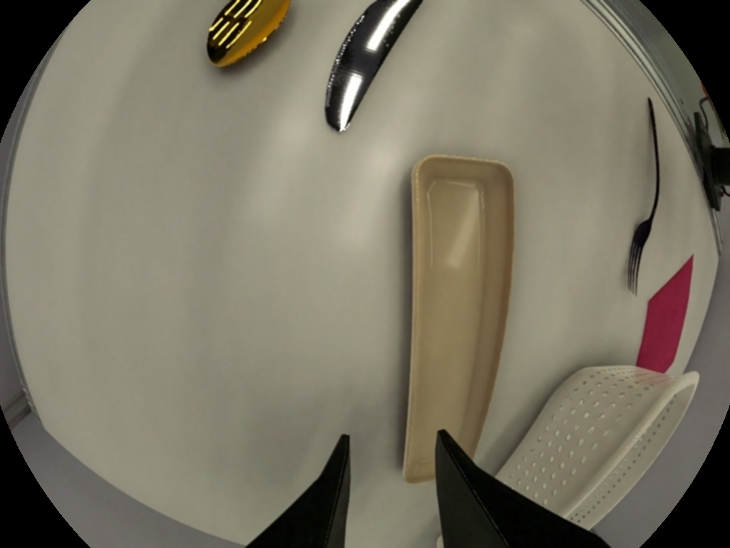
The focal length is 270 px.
> Which is at less depth: the magenta napkin at (659, 308) or the white plastic basket at (574, 477)?
a) the white plastic basket b) the magenta napkin
a)
> What's the range from the camera to the silver knife at (376, 48)?
a) 0.184 m b) 0.625 m c) 0.100 m d) 0.339 m
c)
> What distance separates the gold utensil at (237, 25) from the camera?
a) 0.087 m b) 0.129 m
a)
> Which is more close to camera, the spot at (413, 326) or the spot at (544, 421)?
a) the spot at (413, 326) b) the spot at (544, 421)
a)
> How far are the spot at (544, 421) and the magenta napkin at (659, 308) from each other?
a) 0.905 m b) 0.104 m c) 0.215 m d) 0.441 m
c)
